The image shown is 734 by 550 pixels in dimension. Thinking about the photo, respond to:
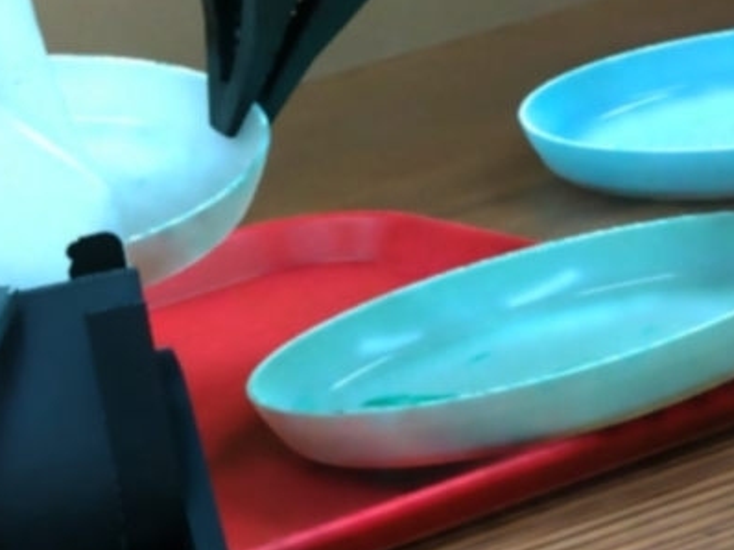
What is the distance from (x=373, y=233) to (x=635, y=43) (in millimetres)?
314

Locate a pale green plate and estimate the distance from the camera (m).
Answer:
(611,336), 1.445 m

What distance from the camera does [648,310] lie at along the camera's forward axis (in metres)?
1.465

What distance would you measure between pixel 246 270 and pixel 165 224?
0.302m

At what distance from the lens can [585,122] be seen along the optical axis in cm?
176.0

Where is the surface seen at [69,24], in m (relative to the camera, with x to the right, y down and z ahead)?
(-0.118, -0.099, 1.857)

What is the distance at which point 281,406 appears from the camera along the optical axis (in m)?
1.438

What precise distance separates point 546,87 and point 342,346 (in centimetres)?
29.4

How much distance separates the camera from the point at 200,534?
0.978m

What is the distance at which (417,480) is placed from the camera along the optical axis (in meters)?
1.378

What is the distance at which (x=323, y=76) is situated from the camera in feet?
6.311

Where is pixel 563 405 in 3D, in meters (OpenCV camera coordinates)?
(0.056, 0.037, 1.334)

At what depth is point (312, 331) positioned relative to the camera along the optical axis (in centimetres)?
147.5

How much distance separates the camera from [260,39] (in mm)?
1385

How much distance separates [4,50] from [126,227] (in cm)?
40.5
